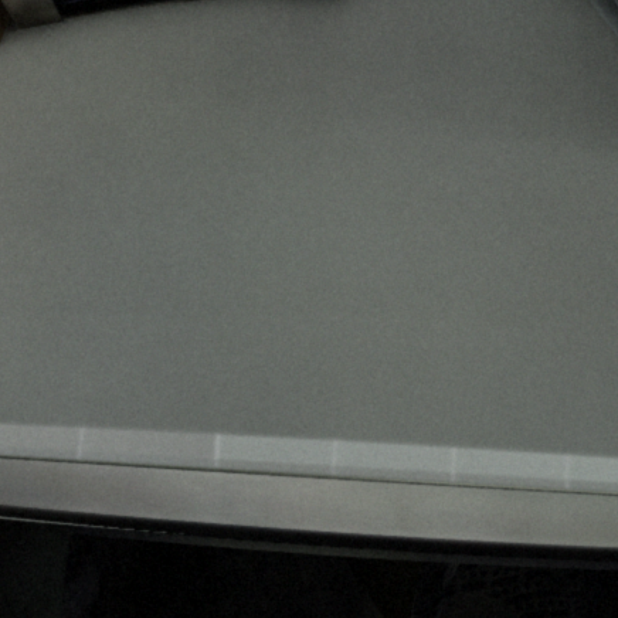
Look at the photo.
Query: At what distance from the camera does the spot at column 99, row 182 appear in metres? Return JSON.
Result: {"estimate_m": 0.226}
Query: Taking the spot at column 81, row 349 as the closer one, how much farther is the spot at column 244, row 61 in metres? Return JSON.
Result: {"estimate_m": 0.042}
Query: What distance separates the spot at column 454, row 33 from the camera in metres? Return JSON.
Result: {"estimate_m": 0.243}
Query: Is the spot at column 574, row 454 nearer to the camera than the spot at column 274, row 108, or the other way round? Return JSON.
Result: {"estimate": "spot at column 574, row 454"}
